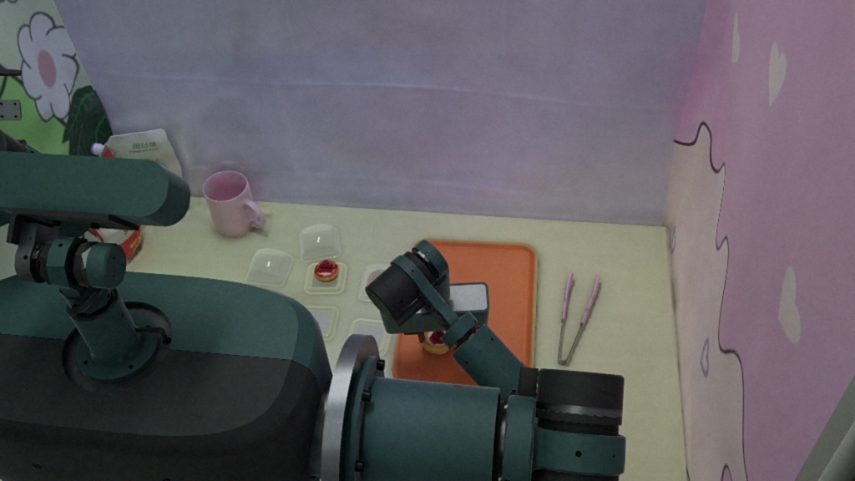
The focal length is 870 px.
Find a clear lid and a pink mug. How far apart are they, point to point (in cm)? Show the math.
Clear lid: pixel (321, 235), depth ≈ 151.7 cm
Pink mug: pixel (230, 210), depth ≈ 152.1 cm
Gap in the image plane ≈ 16.6 cm
Depth gap = 152.1 - 151.7 = 0.4 cm
Distance = sqrt(gap in the image plane^2 + depth gap^2) = sqrt(16.6^2 + 0.4^2) = 16.6 cm
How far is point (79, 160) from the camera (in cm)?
63.4
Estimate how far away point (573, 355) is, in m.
1.362
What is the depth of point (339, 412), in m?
0.696
